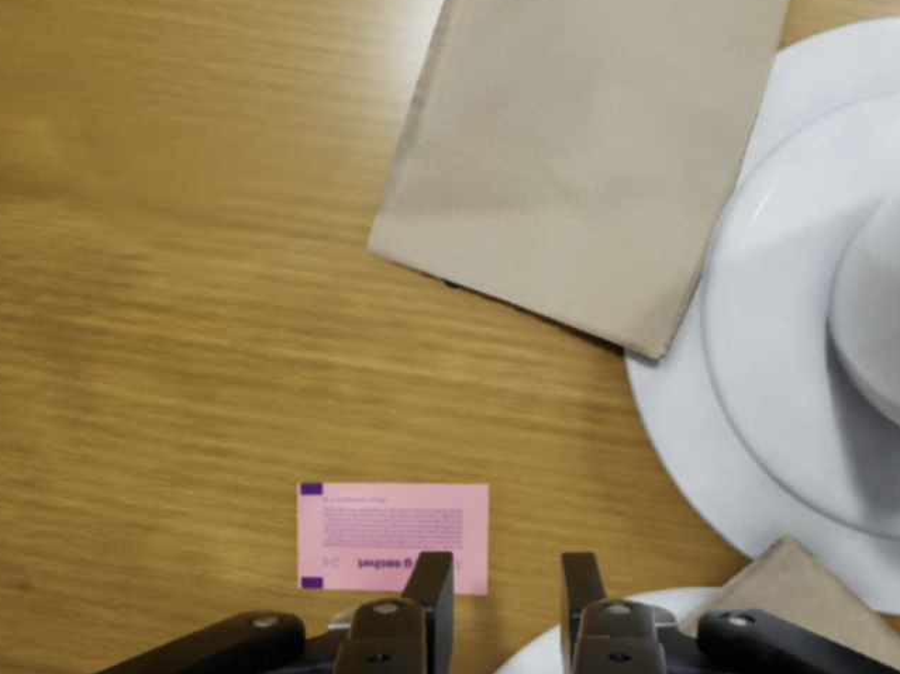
Would the hand remain short of the brown napkin at 675,0 following a 4cm forward move along its axis?
Answer: yep
How big is the gap between the gripper tips and the pink packet at 334,531? Reply in plain English.
Answer: Roughly 10.6cm.
How should I move, left or right, to get my gripper in line with the brown napkin at 675,0? Reply in plain English.
Answer: The brown napkin at 675,0? right.
Euclidean distance, fingertips → the spot at pixel 883,166? Reply in plain English.
Answer: The fingertips are 17.5cm from the spot at pixel 883,166.
Distance from the jaw tips to the spot at pixel 335,125 along the approach axis? Reply in plain English.
Answer: 9.3cm along the approach axis.
Figure out the three-component gripper-frame offset to the spot at pixel 889,58. Reply in plain English.
Answer: That's 12.0cm right, 14.3cm up and 8.5cm forward.
